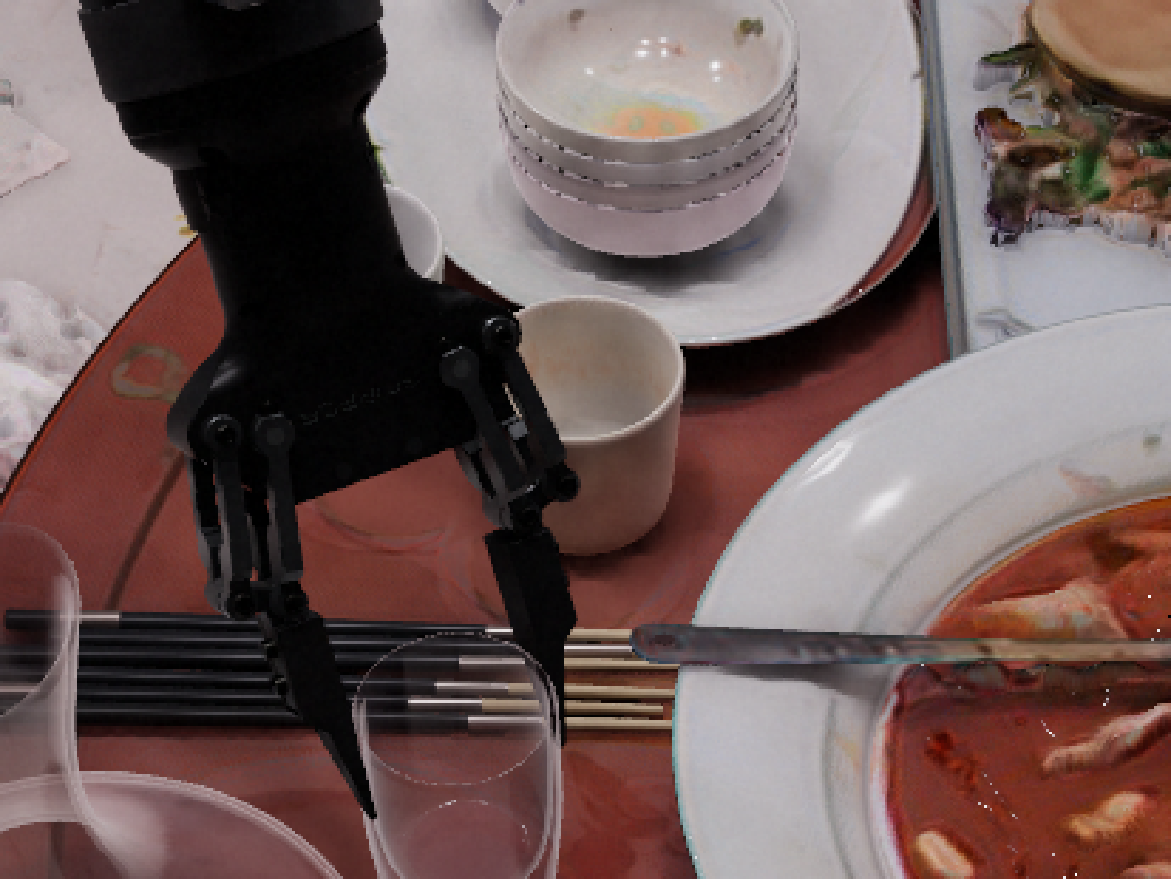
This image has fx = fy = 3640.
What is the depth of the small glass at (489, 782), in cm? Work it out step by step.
Physical size ≈ 5.1 cm
Endpoints: (371, 791), (561, 778)
Size in pixels = sqrt((561 - 371)^2 + (791 - 778)^2) = 190 px
Depth = focal length * physical size / size in pixels = 3640 * 5.1 / 190 = 97.7 cm
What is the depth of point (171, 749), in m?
1.259
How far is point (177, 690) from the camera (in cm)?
126.7
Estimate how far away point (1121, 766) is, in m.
1.147
